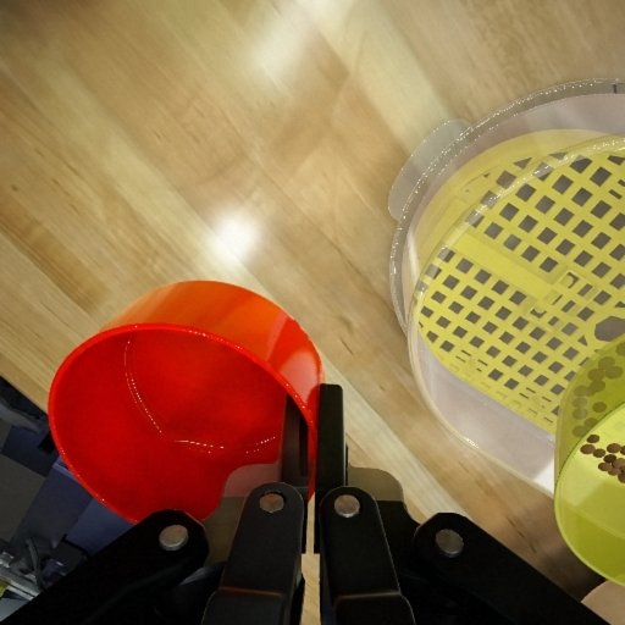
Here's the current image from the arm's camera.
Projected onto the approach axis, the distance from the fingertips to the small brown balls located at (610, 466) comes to 5.2 centimetres.
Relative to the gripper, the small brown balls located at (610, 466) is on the right.
